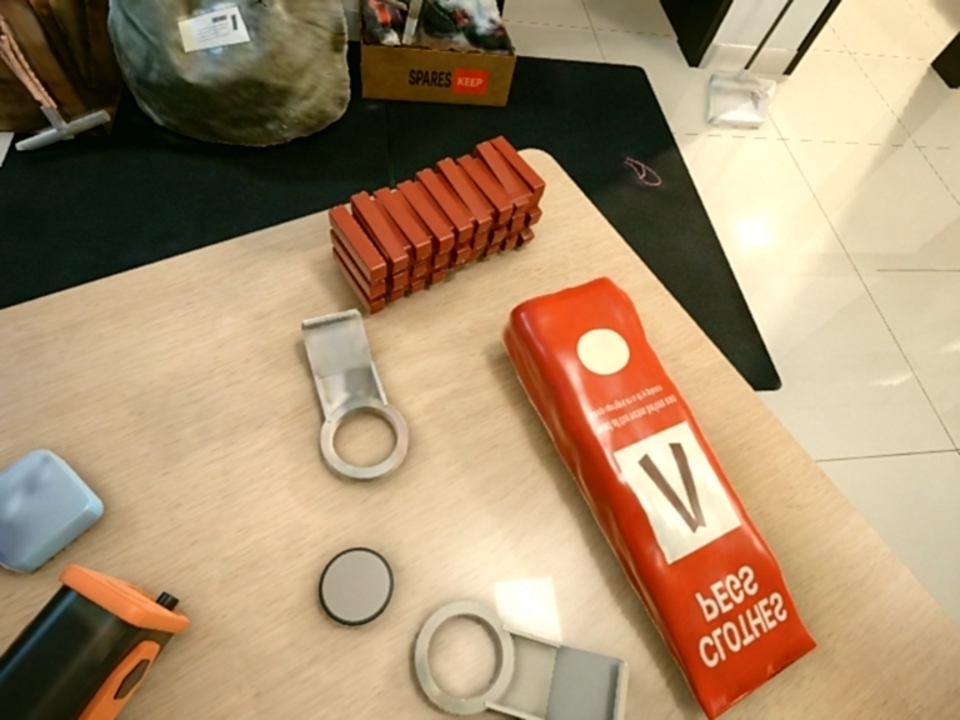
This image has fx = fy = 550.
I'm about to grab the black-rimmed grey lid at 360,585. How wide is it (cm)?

5

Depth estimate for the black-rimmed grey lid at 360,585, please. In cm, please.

37

